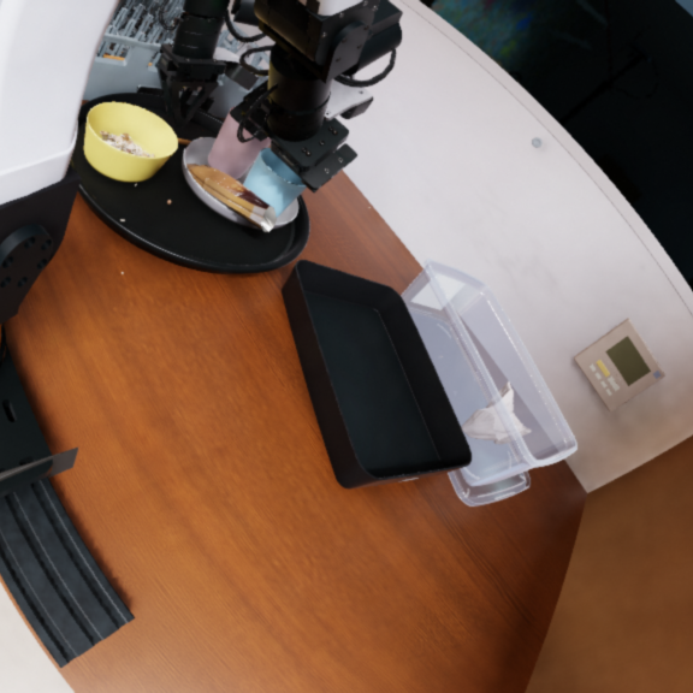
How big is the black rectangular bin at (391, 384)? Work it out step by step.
Real span ~ 26.9 cm
Opposite edges: (338, 270), (408, 479)
Span in the image = sqrt((408 - 338)**2 + (479 - 270)**2) = 220 px
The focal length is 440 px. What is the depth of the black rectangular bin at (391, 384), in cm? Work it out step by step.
Depth = focal length * real span / span in the image = 440 * 26.9 / 220 = 53.8 cm
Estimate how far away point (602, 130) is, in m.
0.672
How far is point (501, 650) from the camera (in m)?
0.398
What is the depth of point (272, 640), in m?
0.264
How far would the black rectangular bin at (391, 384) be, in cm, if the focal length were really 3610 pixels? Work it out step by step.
Depth = focal length * real span / span in the image = 3610 * 26.9 / 220 = 441.4 cm
